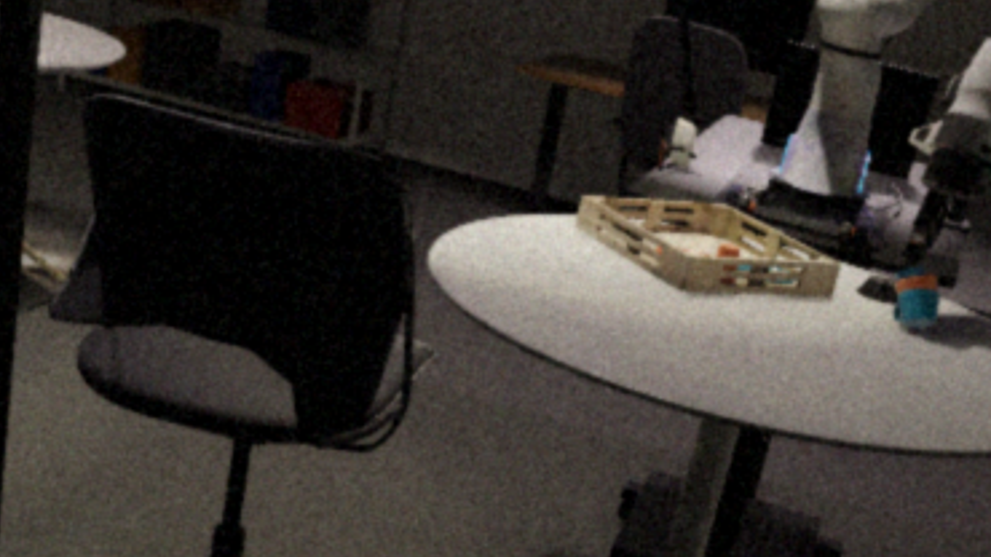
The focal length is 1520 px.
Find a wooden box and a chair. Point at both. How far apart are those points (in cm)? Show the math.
Wooden box: pixel (670, 271), depth ≈ 218.1 cm
Chair: pixel (191, 226), depth ≈ 221.5 cm
Difference across the image ≈ 69.6 cm
Depth difference = 221.5 - 218.1 = 3.4 cm
Total distance = sqrt(difference across the image^2 + depth difference^2) = sqrt(69.6^2 + 3.4^2) = 69.7 cm
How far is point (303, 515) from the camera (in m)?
3.702
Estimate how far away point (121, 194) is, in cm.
222.1
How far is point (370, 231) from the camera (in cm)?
213.6
